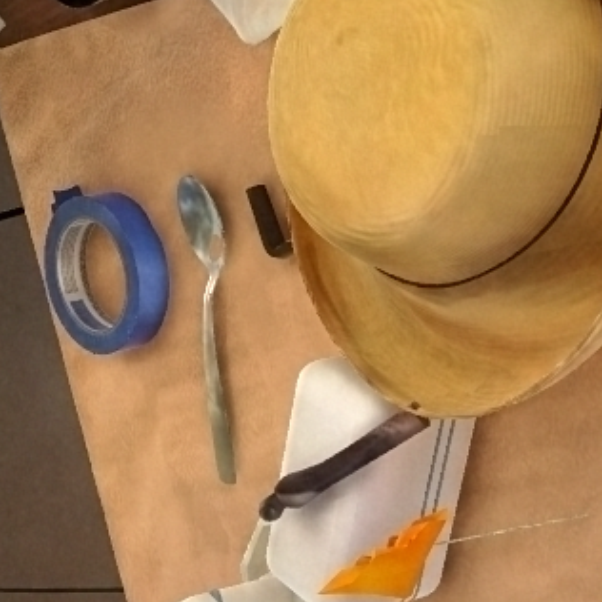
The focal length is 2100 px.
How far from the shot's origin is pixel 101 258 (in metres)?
1.431

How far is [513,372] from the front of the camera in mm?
1086

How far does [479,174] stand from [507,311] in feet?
0.383

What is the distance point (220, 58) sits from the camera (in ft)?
4.261

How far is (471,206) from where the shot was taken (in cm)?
98.4

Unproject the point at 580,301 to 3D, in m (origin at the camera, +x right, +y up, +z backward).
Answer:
(0.140, 0.000, -1.047)

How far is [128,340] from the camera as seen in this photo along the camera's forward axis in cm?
138.3

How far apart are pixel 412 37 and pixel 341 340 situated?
228 mm

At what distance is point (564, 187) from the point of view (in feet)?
3.295

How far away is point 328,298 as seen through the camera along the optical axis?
1186 millimetres

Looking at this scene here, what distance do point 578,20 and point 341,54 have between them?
0.376 ft

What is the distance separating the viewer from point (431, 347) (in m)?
1.136

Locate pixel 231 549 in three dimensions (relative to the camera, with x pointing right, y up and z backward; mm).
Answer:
(-45, -163, -1377)

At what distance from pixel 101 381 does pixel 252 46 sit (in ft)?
0.981
